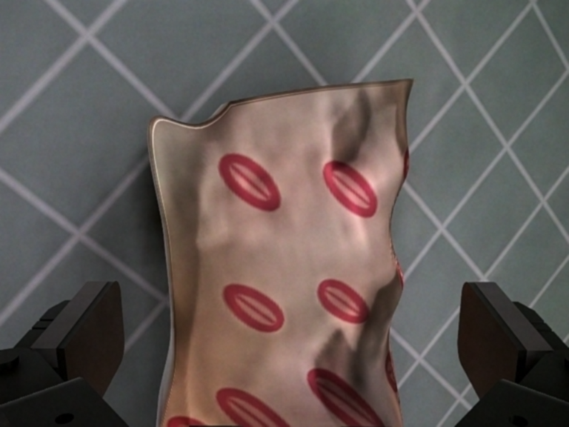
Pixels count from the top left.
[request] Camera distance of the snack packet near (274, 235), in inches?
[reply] 7.0 inches.
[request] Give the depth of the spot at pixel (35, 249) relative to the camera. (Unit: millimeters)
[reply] 186 millimeters.
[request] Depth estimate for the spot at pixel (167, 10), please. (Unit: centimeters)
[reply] 18.7 centimeters.
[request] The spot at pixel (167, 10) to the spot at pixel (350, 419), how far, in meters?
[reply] 0.145 meters.
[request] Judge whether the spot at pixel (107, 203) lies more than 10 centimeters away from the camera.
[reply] Yes.
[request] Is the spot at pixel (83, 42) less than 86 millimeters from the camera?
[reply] No.
